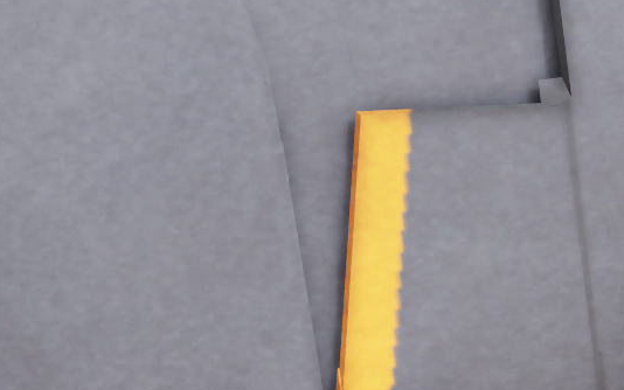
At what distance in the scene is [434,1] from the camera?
206 mm

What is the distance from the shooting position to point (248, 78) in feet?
0.671

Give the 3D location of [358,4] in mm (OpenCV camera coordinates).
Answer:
(12, -50, 206)

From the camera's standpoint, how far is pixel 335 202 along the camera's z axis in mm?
208

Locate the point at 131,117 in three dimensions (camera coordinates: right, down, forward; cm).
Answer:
(-4.7, -2.0, 20.4)

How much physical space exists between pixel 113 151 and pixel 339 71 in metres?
0.063

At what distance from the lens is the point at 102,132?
0.670 ft

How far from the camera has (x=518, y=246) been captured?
0.674 feet

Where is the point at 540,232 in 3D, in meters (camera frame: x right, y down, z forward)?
(0.061, 0.010, 0.205)

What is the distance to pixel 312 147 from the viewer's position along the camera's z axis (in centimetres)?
20.8

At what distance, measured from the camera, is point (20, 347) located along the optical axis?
20.6 centimetres

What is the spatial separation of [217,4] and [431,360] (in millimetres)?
110

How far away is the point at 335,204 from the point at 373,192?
11mm

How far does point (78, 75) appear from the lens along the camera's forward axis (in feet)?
0.670

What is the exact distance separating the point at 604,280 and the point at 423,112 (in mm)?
66

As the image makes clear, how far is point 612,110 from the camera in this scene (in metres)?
0.204

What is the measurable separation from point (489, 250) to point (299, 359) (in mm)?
58
